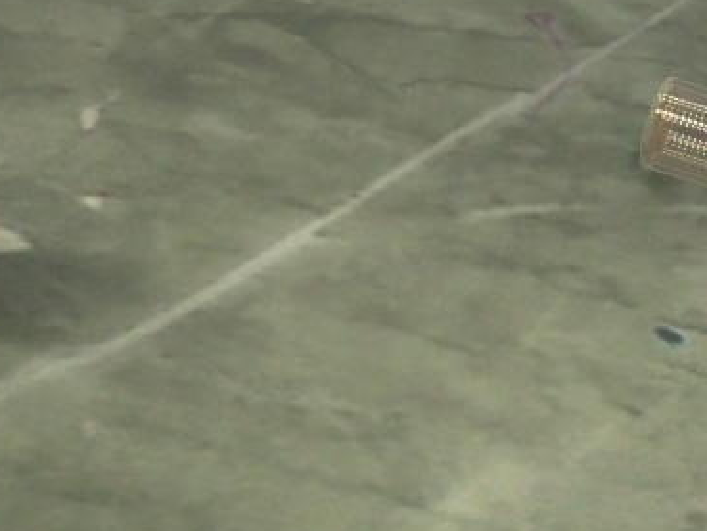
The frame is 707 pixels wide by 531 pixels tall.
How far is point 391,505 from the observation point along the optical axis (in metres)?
0.686

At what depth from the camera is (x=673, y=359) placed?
710 millimetres

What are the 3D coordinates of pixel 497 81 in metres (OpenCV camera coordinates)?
(0.020, -0.026, 0.750)

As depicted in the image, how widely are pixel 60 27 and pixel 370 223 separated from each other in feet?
0.192

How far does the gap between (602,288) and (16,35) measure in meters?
0.094

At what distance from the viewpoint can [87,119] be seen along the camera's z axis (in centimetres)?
73.9

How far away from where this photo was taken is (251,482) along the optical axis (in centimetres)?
68.7

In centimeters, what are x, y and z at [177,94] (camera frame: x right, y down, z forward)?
(-2.5, -2.4, 74.4)

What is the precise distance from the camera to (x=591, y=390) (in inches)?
27.72

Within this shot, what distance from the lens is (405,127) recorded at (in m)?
0.742

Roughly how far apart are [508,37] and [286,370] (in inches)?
3.07

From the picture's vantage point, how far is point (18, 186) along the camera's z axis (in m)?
0.727

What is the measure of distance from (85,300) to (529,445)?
64 mm

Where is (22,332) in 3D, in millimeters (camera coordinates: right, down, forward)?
(-44, 9, 705)

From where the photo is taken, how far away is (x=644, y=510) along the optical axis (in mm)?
688

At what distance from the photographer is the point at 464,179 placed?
2.409 ft

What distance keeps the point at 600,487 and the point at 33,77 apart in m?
0.109
